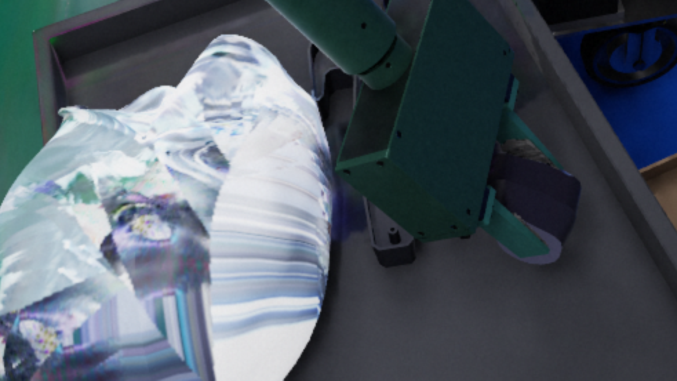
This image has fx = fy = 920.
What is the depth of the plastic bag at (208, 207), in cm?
68.1
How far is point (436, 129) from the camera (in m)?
0.564
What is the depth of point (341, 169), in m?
0.550
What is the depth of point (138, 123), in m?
0.720
